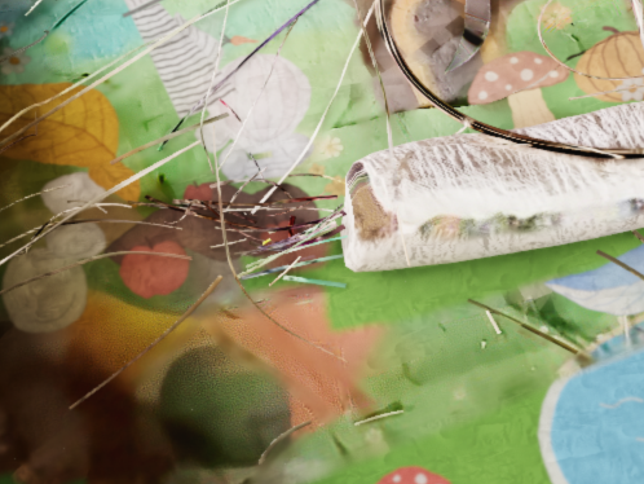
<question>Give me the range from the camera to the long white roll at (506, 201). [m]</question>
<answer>2.63</answer>
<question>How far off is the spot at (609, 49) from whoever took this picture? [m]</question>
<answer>2.81</answer>
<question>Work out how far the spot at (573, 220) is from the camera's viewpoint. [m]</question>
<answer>2.64</answer>
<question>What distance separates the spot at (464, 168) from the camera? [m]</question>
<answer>2.65</answer>
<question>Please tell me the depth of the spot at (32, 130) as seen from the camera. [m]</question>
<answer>2.81</answer>
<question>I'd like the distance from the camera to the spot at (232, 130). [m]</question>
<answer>2.79</answer>
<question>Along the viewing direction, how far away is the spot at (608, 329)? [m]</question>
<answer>2.64</answer>
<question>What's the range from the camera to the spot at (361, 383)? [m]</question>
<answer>2.63</answer>
